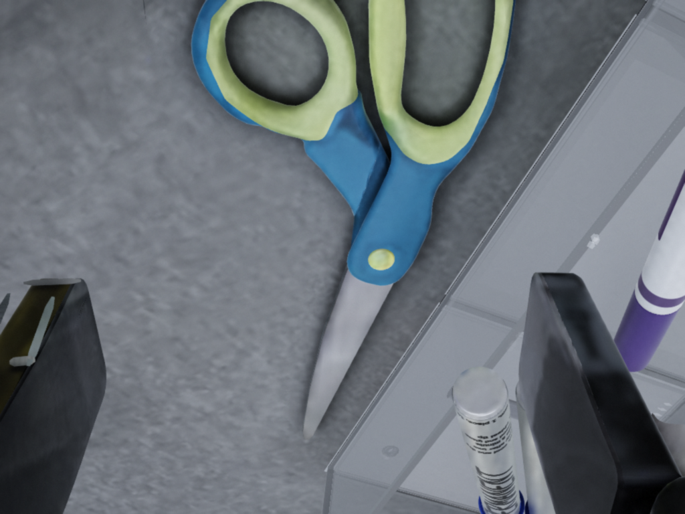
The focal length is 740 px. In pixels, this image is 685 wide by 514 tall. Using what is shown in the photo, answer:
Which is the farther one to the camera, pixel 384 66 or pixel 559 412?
pixel 384 66

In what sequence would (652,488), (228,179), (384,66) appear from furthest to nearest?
1. (228,179)
2. (384,66)
3. (652,488)

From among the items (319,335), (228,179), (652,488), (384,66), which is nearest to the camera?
(652,488)

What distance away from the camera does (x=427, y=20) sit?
204mm

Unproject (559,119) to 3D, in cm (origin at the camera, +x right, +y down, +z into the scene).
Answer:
(6.5, -4.1, 22.2)

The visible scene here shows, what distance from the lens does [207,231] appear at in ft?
0.800

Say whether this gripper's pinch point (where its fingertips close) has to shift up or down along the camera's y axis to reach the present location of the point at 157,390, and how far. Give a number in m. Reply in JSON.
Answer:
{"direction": "down", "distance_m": 0.044}

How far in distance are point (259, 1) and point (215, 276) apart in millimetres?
100

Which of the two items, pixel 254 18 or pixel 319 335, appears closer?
pixel 254 18

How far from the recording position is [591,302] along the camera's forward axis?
0.324 feet

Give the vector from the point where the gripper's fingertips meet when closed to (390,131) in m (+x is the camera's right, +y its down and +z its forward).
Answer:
(0.018, -0.044, 0.095)

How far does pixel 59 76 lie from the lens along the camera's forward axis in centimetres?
21.3

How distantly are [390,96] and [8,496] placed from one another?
0.495ft

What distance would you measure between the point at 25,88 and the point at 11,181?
0.109ft

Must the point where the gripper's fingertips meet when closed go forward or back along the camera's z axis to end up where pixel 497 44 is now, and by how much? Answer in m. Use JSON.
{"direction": "forward", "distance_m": 0.082}

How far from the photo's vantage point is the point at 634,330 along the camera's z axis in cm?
23.9

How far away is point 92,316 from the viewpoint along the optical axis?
0.111 meters

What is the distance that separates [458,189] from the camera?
23.6 centimetres

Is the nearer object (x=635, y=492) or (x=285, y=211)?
(x=635, y=492)

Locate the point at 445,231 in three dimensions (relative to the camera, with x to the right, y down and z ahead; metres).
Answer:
(0.034, -0.009, 0.246)

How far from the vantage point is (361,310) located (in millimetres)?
257

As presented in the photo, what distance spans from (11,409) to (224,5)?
134mm

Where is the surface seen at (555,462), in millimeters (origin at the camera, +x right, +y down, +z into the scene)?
(28, 27, 96)

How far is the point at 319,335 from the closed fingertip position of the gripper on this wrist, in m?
0.157

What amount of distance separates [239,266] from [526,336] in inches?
6.12

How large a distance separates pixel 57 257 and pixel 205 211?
0.056 metres

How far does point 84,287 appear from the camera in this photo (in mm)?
108
